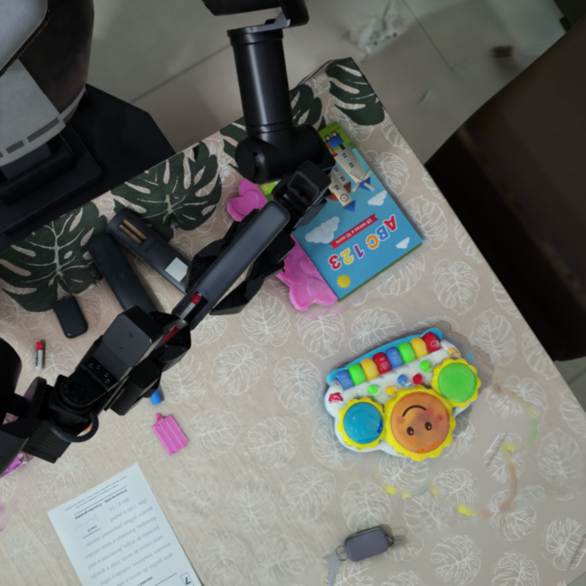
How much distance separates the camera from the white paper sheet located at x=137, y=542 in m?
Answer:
roughly 1.3m
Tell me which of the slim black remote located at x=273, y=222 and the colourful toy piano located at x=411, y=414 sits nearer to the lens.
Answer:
the slim black remote
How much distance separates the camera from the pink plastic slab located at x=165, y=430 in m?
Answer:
roughly 1.3m
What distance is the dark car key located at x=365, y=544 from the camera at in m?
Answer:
roughly 1.3m
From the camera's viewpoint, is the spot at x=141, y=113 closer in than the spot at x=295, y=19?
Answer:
no
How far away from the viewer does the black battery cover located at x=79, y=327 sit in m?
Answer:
roughly 1.3m
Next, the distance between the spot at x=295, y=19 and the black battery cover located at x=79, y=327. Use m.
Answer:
roughly 0.6m
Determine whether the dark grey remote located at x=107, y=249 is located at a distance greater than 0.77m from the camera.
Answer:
yes
